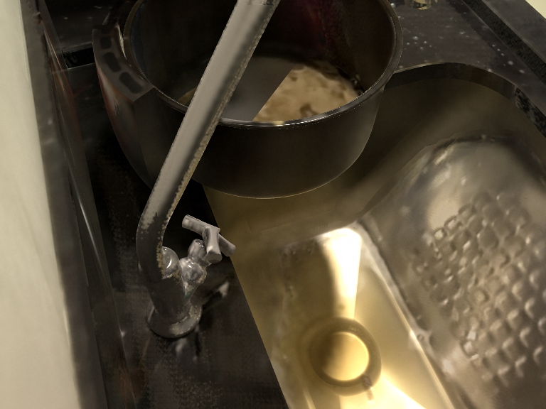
the chrome tap handle at [217, 242] distance from viewpoint: 40.6 centimetres
spatial distance the chrome tap handle at [217, 242] to the metal tap at [170, 300]: 5.0 centimetres
closer to camera (the grey tap spout at [227, 60] vs point [94, 338]): the grey tap spout at [227, 60]
lens-to-point [454, 116] distance: 66.3 centimetres
viewer distance to the metal tap at [170, 300]: 40.1 centimetres
estimated 3D distance, point [368, 20] to the grey tap spout at [227, 60]: 29.0 centimetres
farther item, point [406, 398] vs point [122, 189]: point [406, 398]
